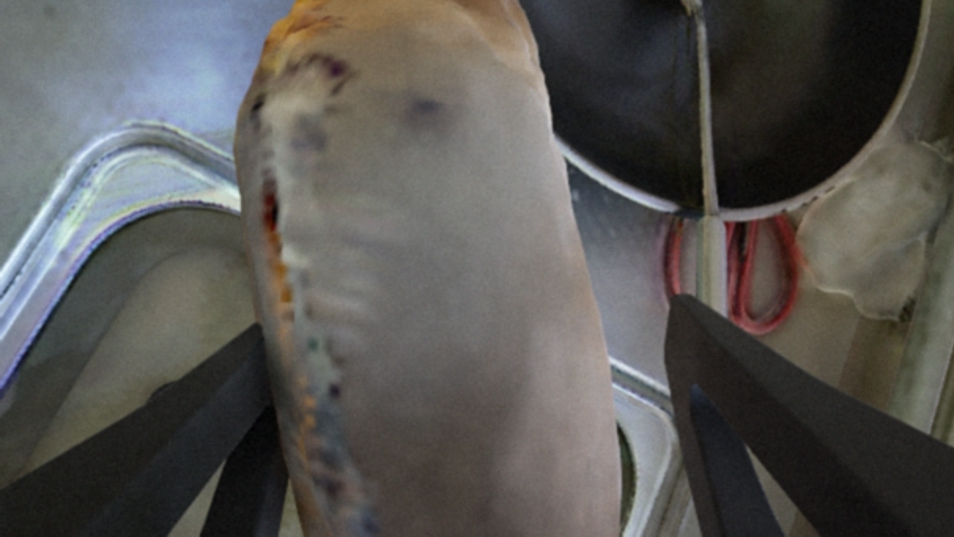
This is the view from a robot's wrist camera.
(1) State the lateral offset of the red scissors seen at (739, 293) with respect to the gripper tips. In centimeters, please. Roughly is fine.
Solution: 17 centimetres right.
(2) In this wrist-cam shot, is the steel slotted spatula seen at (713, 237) on the left or the right side of the fingers?
Solution: Right.
(3) How far forward of the tool tip is the steel slotted spatula, along the tool axis? In centimeters, please. Roughly is fine.
Solution: About 18 centimetres.
(4) Tell me how much farther the gripper must advance to line up with the red scissors seen at (739, 293). In centimeters, please. Roughly is fine.
Solution: About 26 centimetres.
